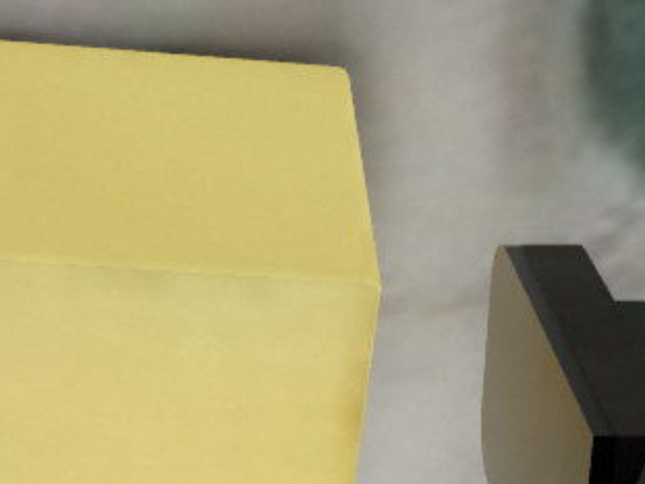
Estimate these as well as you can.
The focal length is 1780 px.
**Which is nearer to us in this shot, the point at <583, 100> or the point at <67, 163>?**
point at <67, 163>

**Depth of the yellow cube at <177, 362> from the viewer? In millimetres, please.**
137

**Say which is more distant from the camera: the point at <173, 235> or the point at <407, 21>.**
point at <407, 21>

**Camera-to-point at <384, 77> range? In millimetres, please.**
165

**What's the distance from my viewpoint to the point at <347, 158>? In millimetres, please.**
148

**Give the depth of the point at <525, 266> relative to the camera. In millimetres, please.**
146

